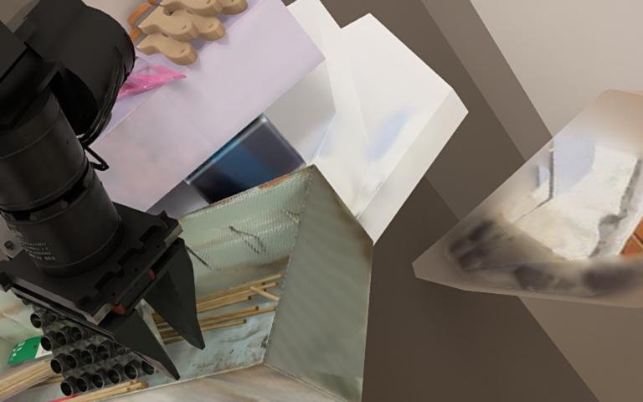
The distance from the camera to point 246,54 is 540 millimetres.
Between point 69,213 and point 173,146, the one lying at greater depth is point 173,146.
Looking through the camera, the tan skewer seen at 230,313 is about 591 millimetres away.
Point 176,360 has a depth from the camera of 608 millimetres.
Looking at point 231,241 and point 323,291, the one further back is point 231,241.
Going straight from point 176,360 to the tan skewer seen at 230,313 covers 64 millimetres.
